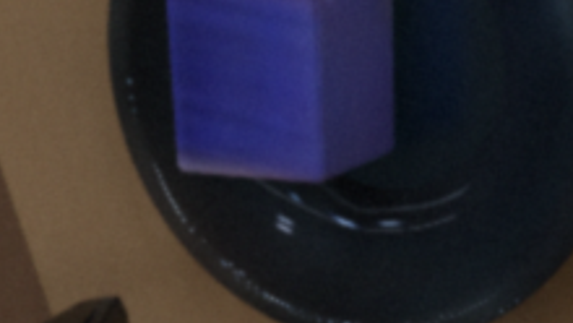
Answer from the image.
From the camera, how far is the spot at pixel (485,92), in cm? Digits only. 17.2
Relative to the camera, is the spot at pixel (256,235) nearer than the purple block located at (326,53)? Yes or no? no
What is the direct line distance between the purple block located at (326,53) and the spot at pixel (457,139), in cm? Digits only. 3.3
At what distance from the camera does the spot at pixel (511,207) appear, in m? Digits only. 0.169
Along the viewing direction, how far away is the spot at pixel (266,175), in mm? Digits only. 163
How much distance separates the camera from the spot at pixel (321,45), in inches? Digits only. 6.1
